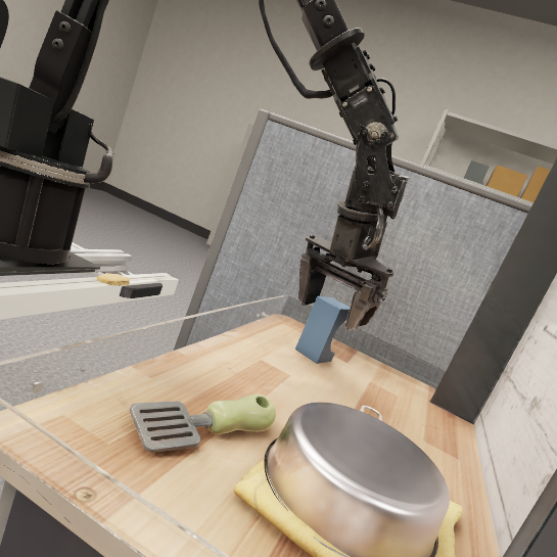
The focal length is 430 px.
The distance from the camera to the silver metal pan seen at (331, 456) is 19.8 cm.
The picture puts the surface at (414, 450) at a depth of 23.7 cm.
Comparing the surface at (104, 452) and the blue arch block seen at (323, 323), the smaller distance from the camera belongs to the surface at (104, 452).
In this image, the depth of the surface at (359, 55) is roughly 34.2 cm.
Of the surface at (261, 5) and the surface at (330, 448), the one farther from the camera is the surface at (261, 5).
In camera coordinates, the surface at (350, 539) has a depth of 18.0 cm.
